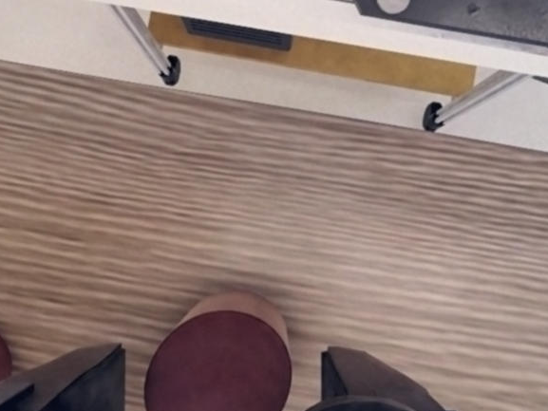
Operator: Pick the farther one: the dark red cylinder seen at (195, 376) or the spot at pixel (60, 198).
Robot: The spot at pixel (60, 198).
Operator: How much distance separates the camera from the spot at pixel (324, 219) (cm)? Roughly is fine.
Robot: 17 centimeters.
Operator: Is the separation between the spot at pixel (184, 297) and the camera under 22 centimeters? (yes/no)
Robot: Yes.
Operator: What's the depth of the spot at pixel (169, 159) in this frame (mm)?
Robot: 170 millimeters.
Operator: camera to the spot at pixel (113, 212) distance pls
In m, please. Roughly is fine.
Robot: 0.17 meters.
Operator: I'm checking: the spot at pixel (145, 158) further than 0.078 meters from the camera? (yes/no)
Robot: Yes.
